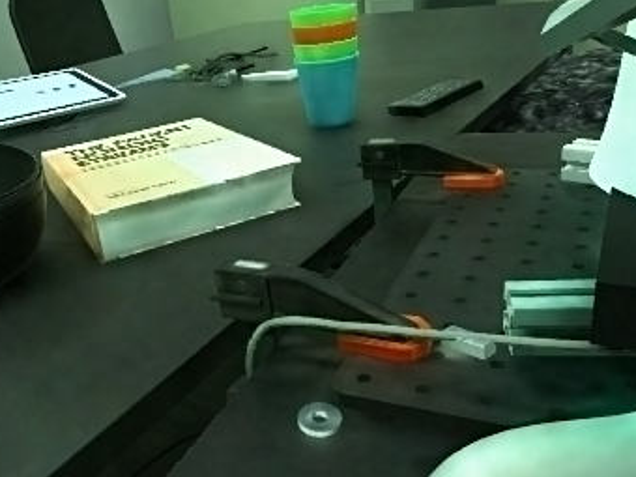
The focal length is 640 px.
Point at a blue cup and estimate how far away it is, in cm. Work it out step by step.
Location: (332, 96)
Opposite edges: (326, 60), (334, 127)
Size in the image = √((334 - 326)² + (127 - 60)²) = 67 px
Physical size ≈ 8.3 cm
Distance = focal length × physical size / size in the image = 640 × 8.3 / 67 = 79.3 cm
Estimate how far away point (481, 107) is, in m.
0.807
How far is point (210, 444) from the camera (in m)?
0.264
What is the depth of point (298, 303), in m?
0.309
